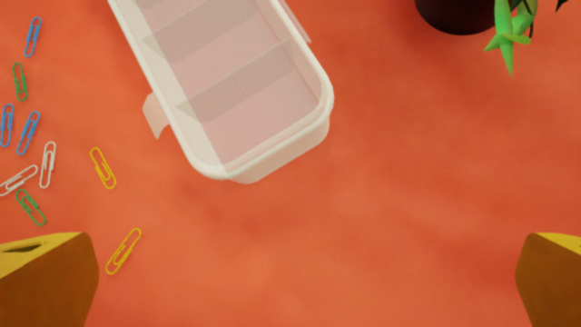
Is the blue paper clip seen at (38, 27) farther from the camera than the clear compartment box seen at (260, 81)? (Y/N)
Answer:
Y
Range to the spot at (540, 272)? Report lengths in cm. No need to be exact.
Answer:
9 cm
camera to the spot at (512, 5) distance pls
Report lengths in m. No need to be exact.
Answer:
0.13 m
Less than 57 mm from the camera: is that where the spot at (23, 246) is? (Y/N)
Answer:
N
